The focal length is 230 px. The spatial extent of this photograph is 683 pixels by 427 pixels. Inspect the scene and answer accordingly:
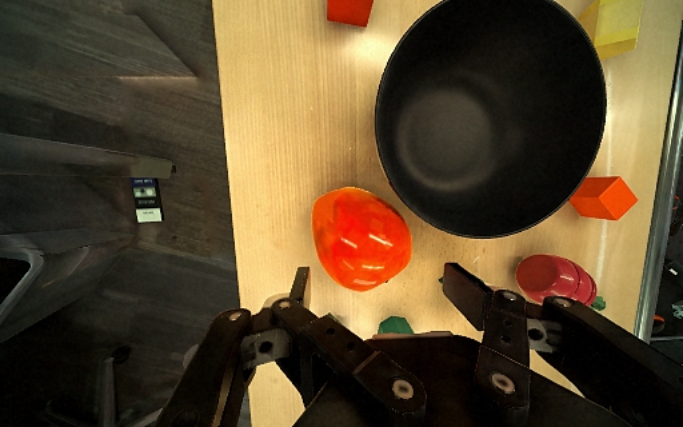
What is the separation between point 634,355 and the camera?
7.0 centimetres

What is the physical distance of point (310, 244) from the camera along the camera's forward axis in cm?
23.1

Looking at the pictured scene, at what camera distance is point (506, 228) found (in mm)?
179

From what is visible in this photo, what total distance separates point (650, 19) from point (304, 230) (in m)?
0.398

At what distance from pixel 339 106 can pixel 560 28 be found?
0.169 metres

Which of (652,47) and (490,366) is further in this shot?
(652,47)

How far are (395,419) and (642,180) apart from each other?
377 millimetres

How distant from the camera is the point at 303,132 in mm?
217

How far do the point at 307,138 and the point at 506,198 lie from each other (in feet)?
0.625

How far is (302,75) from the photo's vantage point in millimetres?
210

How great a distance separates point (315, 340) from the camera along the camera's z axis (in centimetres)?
7.2

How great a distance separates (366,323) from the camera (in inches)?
9.73

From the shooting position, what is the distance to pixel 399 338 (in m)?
0.081

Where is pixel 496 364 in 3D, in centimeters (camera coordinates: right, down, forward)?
(4.3, 4.2, 6.3)

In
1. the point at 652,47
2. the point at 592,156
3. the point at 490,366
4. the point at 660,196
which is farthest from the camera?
the point at 660,196

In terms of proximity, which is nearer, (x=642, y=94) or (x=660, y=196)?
(x=642, y=94)

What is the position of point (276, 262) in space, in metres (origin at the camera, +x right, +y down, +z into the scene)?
(-0.065, 0.049, 0.231)

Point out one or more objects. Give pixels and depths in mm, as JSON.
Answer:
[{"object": "fruit", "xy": [371, 230], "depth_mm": 160}, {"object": "black bowl", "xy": [468, 84], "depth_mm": 215}, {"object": "red-orange block", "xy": [618, 199], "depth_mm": 213}]
